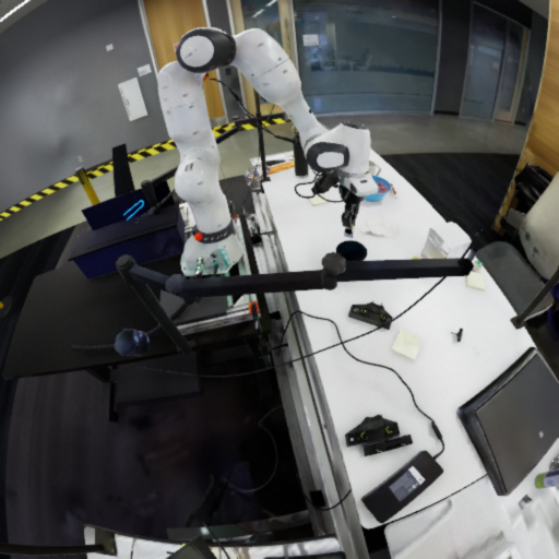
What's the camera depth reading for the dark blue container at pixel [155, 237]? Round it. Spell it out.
ninety-six centimetres

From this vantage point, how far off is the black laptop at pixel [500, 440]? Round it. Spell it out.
forty-seven centimetres

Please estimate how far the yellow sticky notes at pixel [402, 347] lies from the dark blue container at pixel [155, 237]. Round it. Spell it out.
ninety-two centimetres

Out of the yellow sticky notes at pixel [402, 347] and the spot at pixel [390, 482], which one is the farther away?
the yellow sticky notes at pixel [402, 347]

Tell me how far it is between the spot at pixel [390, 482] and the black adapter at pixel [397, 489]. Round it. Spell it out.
three centimetres

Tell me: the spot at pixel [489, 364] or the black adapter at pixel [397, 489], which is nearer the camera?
the black adapter at pixel [397, 489]

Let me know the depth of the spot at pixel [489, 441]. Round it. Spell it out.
forty-eight centimetres

